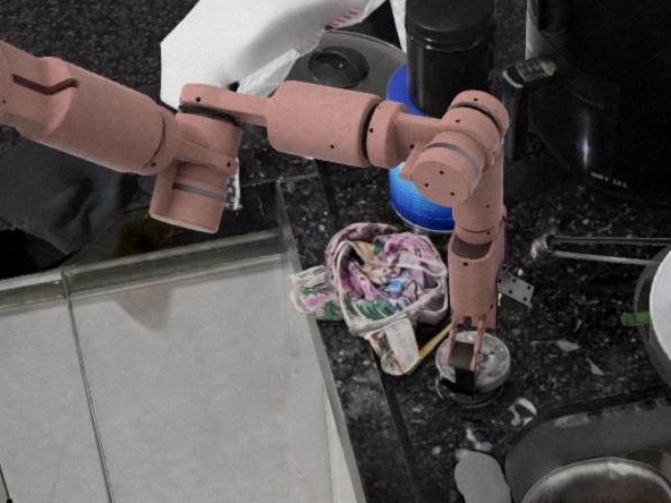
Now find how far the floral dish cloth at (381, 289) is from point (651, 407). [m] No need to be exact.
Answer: approximately 0.3 m
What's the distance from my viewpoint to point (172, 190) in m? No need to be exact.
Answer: approximately 1.7 m
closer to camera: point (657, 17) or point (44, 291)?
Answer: point (657, 17)
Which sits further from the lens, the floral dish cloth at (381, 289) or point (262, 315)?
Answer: point (262, 315)
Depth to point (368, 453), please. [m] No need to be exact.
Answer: approximately 1.8 m
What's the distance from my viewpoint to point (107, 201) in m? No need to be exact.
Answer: approximately 2.1 m
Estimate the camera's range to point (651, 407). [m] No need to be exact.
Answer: approximately 1.9 m
